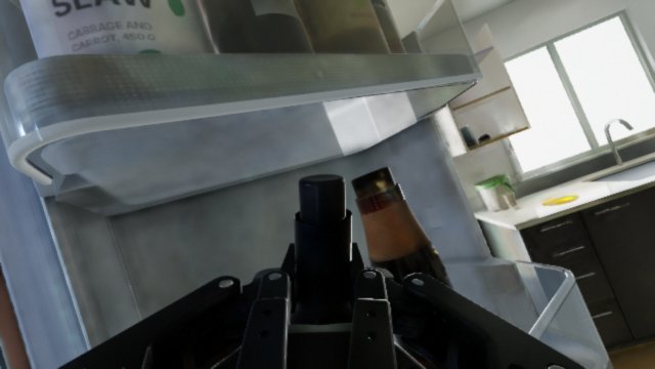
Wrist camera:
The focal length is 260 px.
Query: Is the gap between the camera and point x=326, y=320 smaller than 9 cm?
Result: No
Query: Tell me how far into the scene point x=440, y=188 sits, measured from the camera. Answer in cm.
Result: 34.8 cm
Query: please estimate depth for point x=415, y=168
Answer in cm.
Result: 36.8 cm
